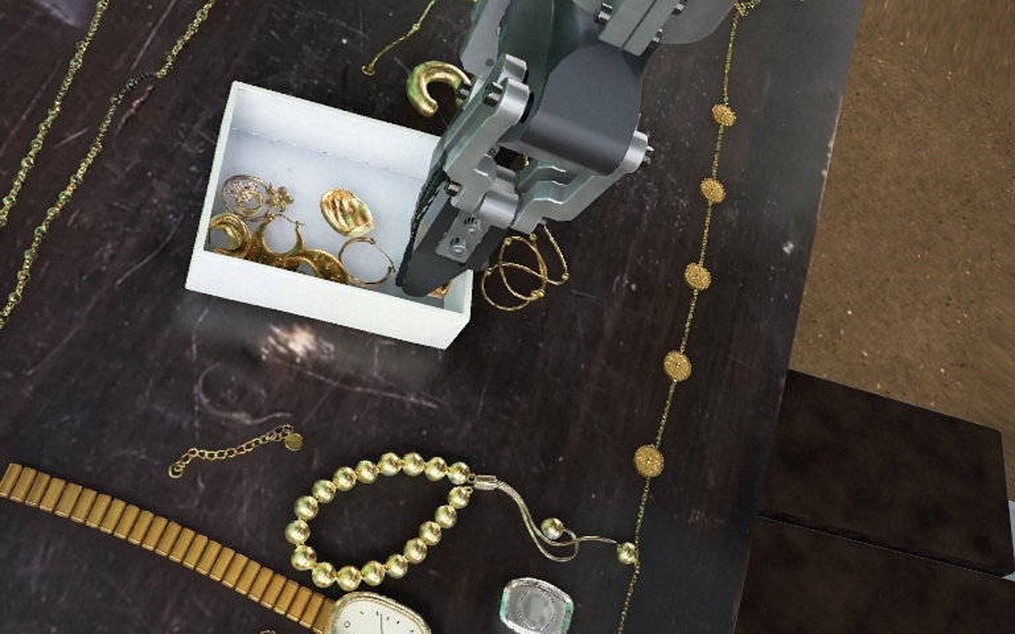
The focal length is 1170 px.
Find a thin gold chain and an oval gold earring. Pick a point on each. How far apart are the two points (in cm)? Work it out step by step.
Thin gold chain: pixel (534, 292), depth ~ 39.9 cm
Oval gold earring: pixel (342, 214), depth ~ 38.6 cm
Gap in the image plane ~ 6.8 cm
Depth gap = 39.9 - 38.6 = 1.3 cm
Straight-line distance = sqrt(gap in the image plane**2 + depth gap**2) = sqrt(6.8**2 + 1.3**2) = 6.9 cm
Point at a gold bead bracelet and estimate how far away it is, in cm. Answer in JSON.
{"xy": [631, 554], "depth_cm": 36.5}
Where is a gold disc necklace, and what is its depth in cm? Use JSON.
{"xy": [701, 280], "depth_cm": 43.0}
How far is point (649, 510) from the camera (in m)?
0.383
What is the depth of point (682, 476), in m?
0.393
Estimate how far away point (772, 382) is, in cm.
42.4
